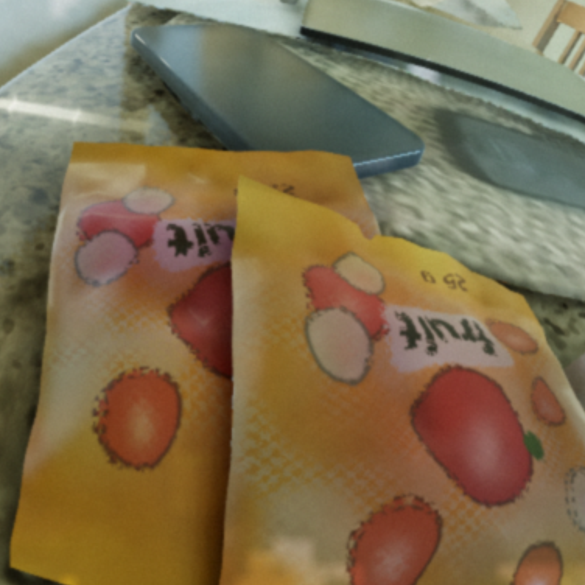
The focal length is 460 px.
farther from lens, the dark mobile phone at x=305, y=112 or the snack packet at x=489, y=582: The dark mobile phone.
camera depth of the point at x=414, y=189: 15.9 cm.
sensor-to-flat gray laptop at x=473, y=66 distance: 26.5 cm.
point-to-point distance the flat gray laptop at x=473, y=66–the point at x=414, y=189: 17.2 cm.
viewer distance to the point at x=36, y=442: 6.8 cm.
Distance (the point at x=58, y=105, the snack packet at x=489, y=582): 19.7 cm.
